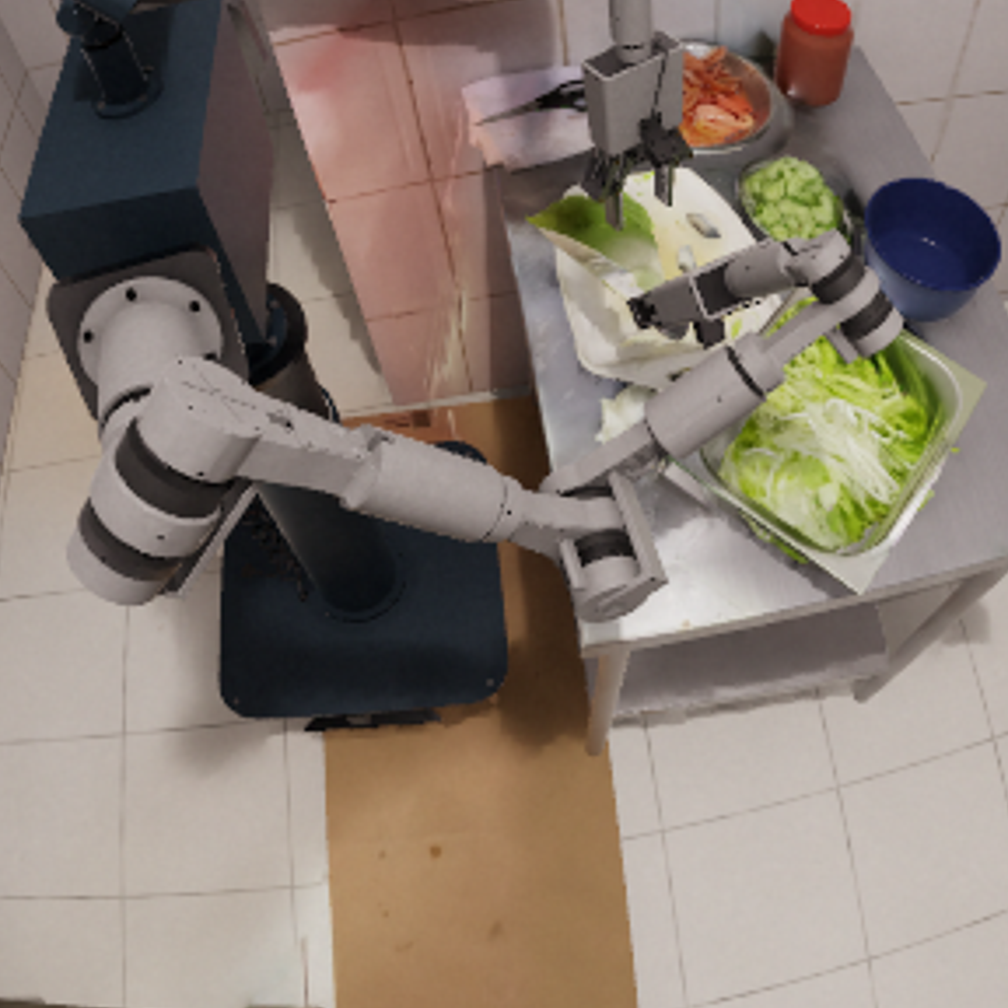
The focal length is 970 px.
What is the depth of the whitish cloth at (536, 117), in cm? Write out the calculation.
True size ≈ 16.5 cm
Edges: (469, 130), (573, 111)
Size in the image = sqrt((573 - 469)^2 + (130 - 111)^2) = 106 px
Depth = focal length * true size / size in the image = 970 * 16.5 / 106 = 151.0 cm
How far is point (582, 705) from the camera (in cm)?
179.9
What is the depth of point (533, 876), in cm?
162.9
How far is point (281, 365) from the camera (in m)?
1.10
